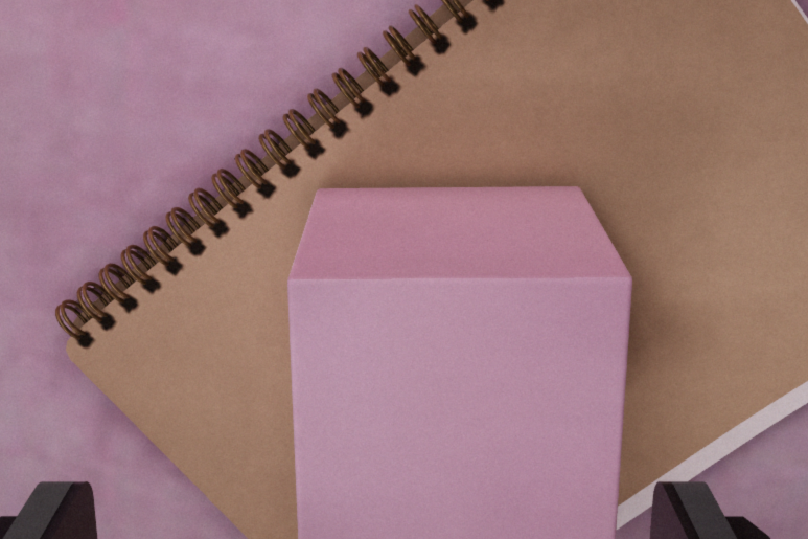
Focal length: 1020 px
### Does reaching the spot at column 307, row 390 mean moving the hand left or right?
Left, as far as I can tell.

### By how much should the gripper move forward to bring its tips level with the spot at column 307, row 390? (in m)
0.049 m or so.

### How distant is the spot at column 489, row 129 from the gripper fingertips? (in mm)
Something like 125 mm.

